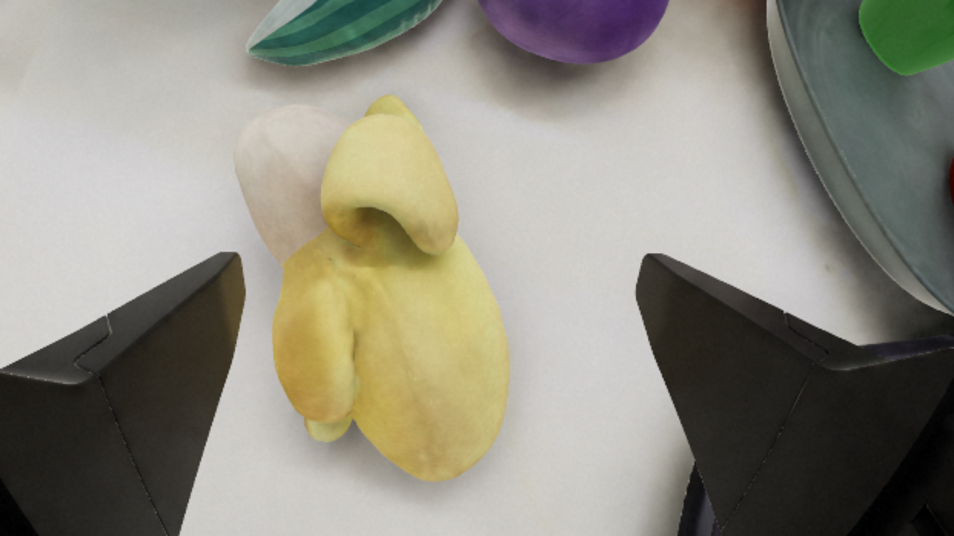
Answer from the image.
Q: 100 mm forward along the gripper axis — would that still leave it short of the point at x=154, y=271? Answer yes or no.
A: No.
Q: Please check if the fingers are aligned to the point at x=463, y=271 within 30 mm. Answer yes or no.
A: Yes.
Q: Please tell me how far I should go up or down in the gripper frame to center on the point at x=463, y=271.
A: Down by 17 mm.
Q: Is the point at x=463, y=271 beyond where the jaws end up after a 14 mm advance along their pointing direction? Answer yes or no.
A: Yes.
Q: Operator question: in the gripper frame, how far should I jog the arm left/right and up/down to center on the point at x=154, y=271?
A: Left by 101 mm / down by 42 mm.
